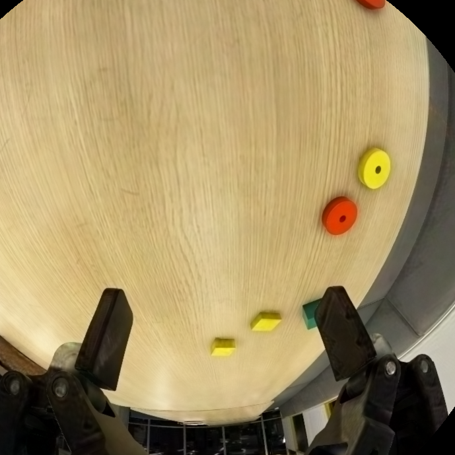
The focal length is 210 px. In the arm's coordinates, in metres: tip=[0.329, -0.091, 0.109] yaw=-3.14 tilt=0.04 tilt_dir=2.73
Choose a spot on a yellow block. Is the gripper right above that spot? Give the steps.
Yellow block: at (227, 349)
Spot straight below the gripper: (213, 202)
Error right in the picture ≈ 0.027 m
Error up in the picture ≈ -0.229 m
Picture right, in the arm's axes = (cos(yaw), sin(yaw)) = (cos(-3.14), sin(-3.14)) = (-1.000, -0.002)
Picture up, in the arm's axes = (-sin(yaw), cos(yaw)) = (0.002, -1.000)
Move = error right × picture right + error up × picture up = 0.027 × (-1.000, -0.002) + (-0.229) × (0.002, -1.000) = (-0.027, 0.229) m
New position = tip + move = (0.329, -0.091) + (-0.027, 0.229) = (0.302, 0.138) m
Distance to move = √((-0.027)² + 0.229²) = 0.231 m
Lined up (within 0.02 m)? 0.231 ≥ 0.02, so no
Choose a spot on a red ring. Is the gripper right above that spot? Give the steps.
Red ring: at (340, 207)
Spot straight below the gripper: (213, 202)
Error right in the picture ≈ 0.108 m
Error up in the picture ≈ 0.004 m
Picture right, in the arm's axes = (cos(yaw), sin(yaw)) = (cos(-3.14), sin(-3.14)) = (-1.000, -0.002)
Picture up, in the arm's axes = (-sin(yaw), cos(yaw)) = (0.002, -1.000)
Move = error right × picture right + error up × picture up = 0.108 × (-1.000, -0.002) + 0.004 × (0.002, -1.000) = (-0.108, -0.004) m
New position = tip + move = (0.329, -0.091) + (-0.108, -0.004) = (0.221, -0.095) m
Distance to move = √((-0.108)² + (-0.004)²) = 0.108 m
Lined up (within 0.02 m)? 0.108 ≥ 0.02, so no
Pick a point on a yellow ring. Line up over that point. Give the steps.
Yellow ring: at (372, 163)
Spot straight below the gripper: (213, 202)
Error right in the picture ≈ 0.132 m
Error up in the picture ≈ 0.047 m
Picture right, in the arm's axes = (cos(yaw), sin(yaw)) = (cos(-3.14), sin(-3.14)) = (-1.000, -0.002)
Picture up, in the arm's axes = (-sin(yaw), cos(yaw)) = (0.002, -1.000)
Move = error right × picture right + error up × picture up = 0.132 × (-1.000, -0.002) + 0.047 × (0.002, -1.000) = (-0.132, -0.047) m
New position = tip + move = (0.329, -0.091) + (-0.132, -0.047) = (0.197, -0.138) m
Distance to move = √((-0.132)² + (-0.047)²) = 0.140 m
Lined up before the move (within 0.02 m)? 0.140 ≥ 0.02, so no
